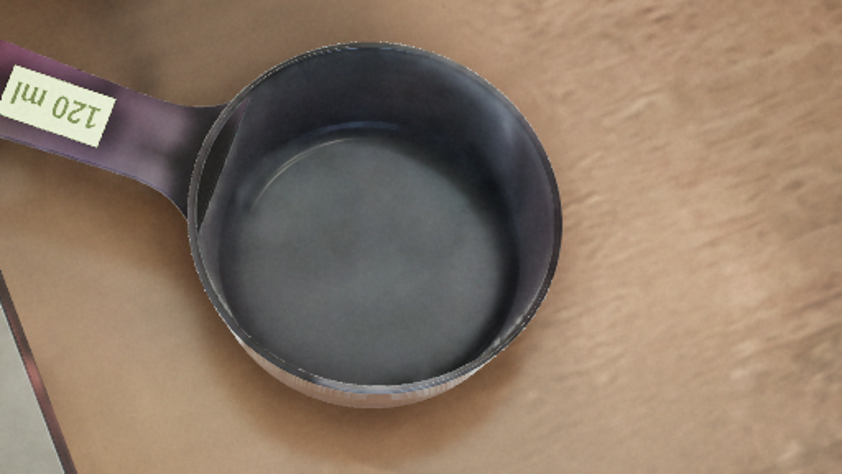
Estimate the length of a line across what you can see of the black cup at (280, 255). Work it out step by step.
True size ≈ 7.2 cm
Endpoints: (280, 381), (281, 62)
Size in the image = √((281 − 280)² + (381 − 62)²) = 319 px
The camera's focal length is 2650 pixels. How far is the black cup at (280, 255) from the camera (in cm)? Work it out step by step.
Distance from the camera = focal length × true size ÷ size in the image = 2650 × 7.2 ÷ 319 = 59.8 cm
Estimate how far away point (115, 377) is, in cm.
61.8
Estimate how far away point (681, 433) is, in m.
0.62
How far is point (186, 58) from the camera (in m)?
0.64
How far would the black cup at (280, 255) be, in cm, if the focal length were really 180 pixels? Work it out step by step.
Distance from the camera = focal length × true size ÷ size in the image = 180 × 7.2 ÷ 319 = 4.1 cm
